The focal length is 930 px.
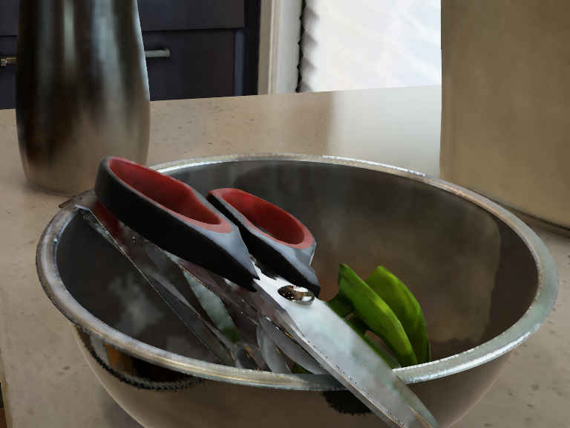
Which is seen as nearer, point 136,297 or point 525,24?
point 136,297

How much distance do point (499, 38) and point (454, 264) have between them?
18.6cm

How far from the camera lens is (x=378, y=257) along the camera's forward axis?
0.45 meters

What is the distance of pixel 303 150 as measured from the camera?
2.257 feet

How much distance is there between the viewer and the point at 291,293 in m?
0.30

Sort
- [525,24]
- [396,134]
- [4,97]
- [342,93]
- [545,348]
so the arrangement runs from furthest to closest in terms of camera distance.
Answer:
[4,97], [342,93], [396,134], [525,24], [545,348]

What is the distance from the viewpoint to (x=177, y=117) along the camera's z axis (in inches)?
29.28

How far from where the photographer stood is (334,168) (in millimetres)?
448

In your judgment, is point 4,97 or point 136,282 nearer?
point 136,282

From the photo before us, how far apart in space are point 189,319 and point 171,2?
1.59 m

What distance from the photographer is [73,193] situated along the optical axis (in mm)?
584

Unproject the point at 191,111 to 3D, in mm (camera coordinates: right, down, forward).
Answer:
(-76, -84, 760)

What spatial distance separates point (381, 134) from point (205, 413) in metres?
0.47

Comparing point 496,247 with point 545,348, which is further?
point 545,348

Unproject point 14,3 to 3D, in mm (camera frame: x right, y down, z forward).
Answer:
(-518, -403, 1772)

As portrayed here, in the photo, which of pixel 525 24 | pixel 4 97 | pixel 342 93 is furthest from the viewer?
pixel 4 97

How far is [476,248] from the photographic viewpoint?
410mm

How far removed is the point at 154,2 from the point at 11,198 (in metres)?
1.36

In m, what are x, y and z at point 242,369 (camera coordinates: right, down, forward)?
(-0.013, 0.047, 0.278)

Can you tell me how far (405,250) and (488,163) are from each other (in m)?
0.17

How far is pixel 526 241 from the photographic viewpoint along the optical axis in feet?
1.23

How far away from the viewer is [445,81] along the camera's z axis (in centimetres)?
60.9

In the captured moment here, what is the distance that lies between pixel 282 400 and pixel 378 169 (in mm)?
181
